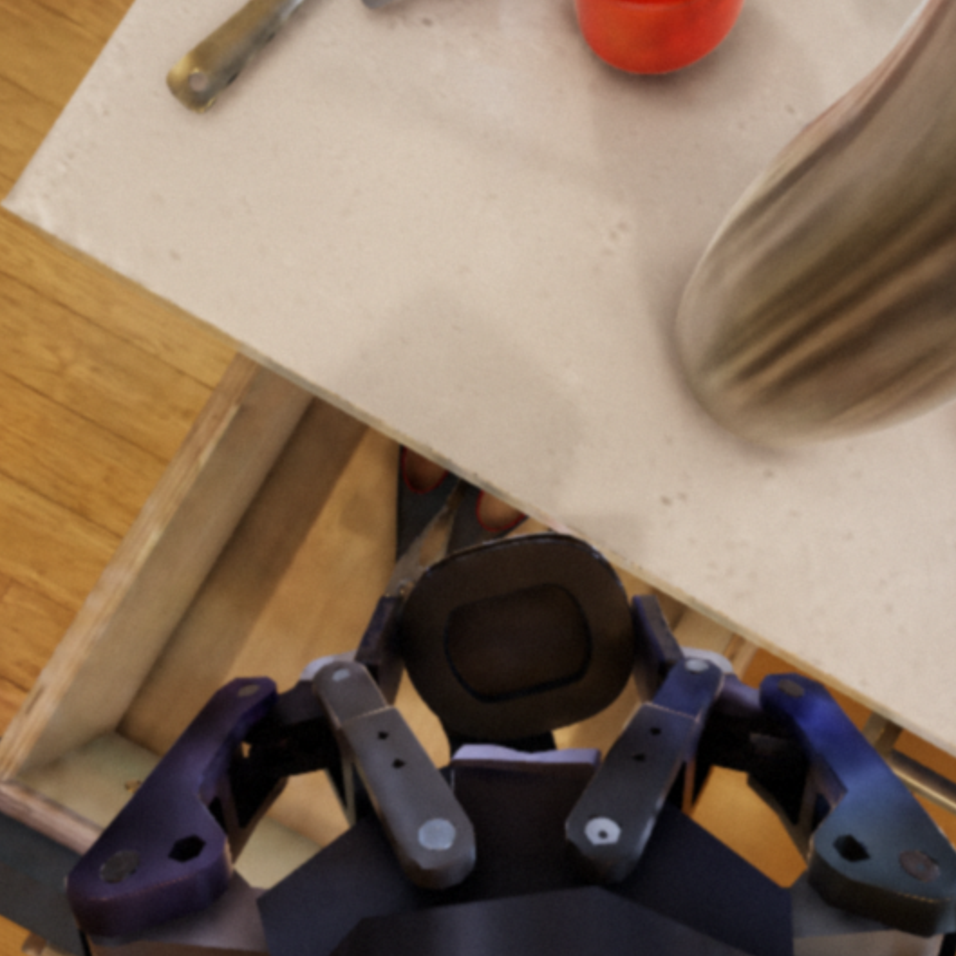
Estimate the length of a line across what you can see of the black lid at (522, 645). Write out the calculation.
Actual span: about 6.3 cm
Edges: (408, 674), (632, 618)
Span in the image = sqrt((632 - 408)^2 + (674 - 618)^2) = 231 px
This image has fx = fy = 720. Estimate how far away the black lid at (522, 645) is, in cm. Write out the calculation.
Depth = focal length * actual span / span in the image = 720 * 6.3 / 231 = 19.6 cm
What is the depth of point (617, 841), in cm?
11.1
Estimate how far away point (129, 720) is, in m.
0.39
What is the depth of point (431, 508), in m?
0.39
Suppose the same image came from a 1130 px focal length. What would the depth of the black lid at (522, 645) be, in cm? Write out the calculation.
Depth = focal length * actual span / span in the image = 1130 * 6.3 / 231 = 30.8 cm
